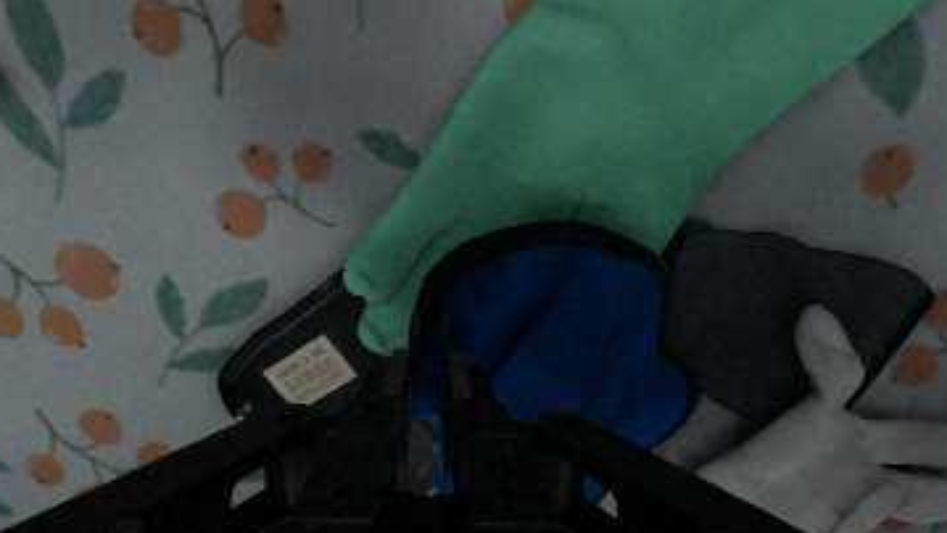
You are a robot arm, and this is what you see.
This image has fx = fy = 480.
The remaining forward travel before the fingers are even with the white glove at (x=813, y=465) is 7.2 cm.
For a straight-on approach to the white glove at (x=813, y=465), shift the end effector 19.2 cm right and 7.6 cm down.
In this camera frame, the fingers aim at the gray cloth at (x=721, y=283) once they move up.
The forward distance from the fingertips along the tool axis to the gray cloth at (x=721, y=283) is 7.2 cm.
In this image, the gray cloth at (x=721, y=283) sits on the gripper's right.
